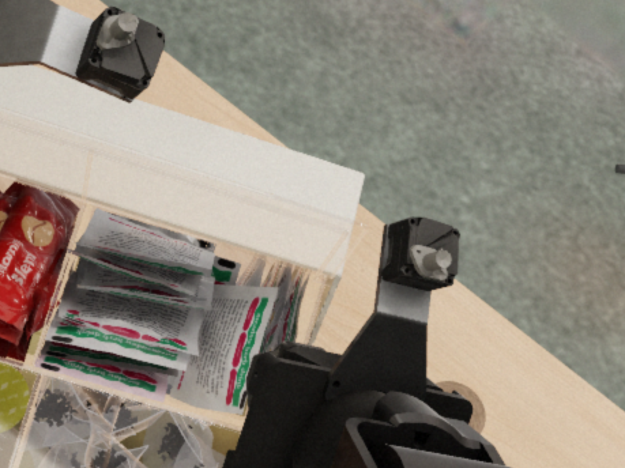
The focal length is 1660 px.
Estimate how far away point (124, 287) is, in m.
0.852
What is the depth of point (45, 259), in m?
0.857
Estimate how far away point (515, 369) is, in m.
1.158
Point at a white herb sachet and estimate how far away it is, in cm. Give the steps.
Position in the image: (183, 256)
Opposite edges: (87, 226), (212, 264)
Apparent size = √((212 - 87)² + (264 - 226)²) = 131 px
Actual size ≈ 6.9 cm
Distance from the camera = focal length × actual size / apparent size = 1660 × 6.9 / 131 = 87.4 cm
